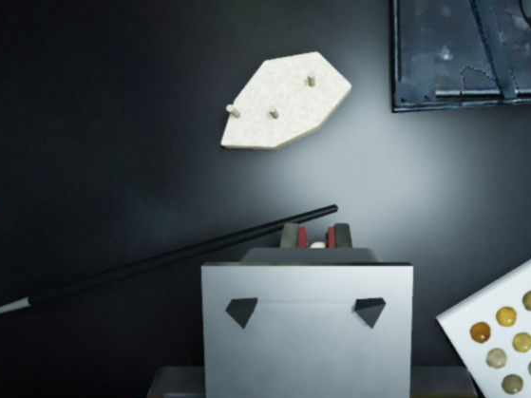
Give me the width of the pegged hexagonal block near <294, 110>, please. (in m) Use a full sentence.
The span of the pegged hexagonal block near <294, 110> from edge to edge is 0.035 metres.
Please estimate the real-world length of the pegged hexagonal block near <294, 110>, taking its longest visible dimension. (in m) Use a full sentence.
The longest side of the pegged hexagonal block near <294, 110> is approximately 0.052 metres.
